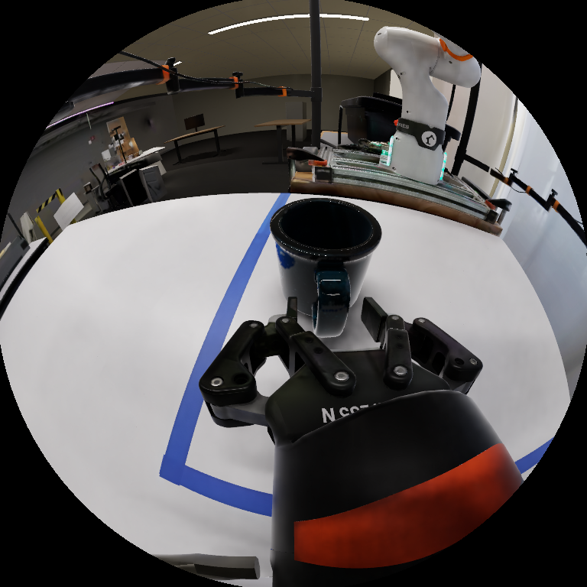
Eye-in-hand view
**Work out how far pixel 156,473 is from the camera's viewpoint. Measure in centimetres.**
11.0cm or so.

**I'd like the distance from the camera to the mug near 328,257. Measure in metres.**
0.147m.

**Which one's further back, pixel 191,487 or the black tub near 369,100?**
Probably the black tub near 369,100.

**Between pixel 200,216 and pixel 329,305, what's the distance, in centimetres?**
Estimated: 36.4cm.

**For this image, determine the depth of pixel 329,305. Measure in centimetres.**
The depth is 14.8cm.

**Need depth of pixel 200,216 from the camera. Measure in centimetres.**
It's about 38.1cm away.

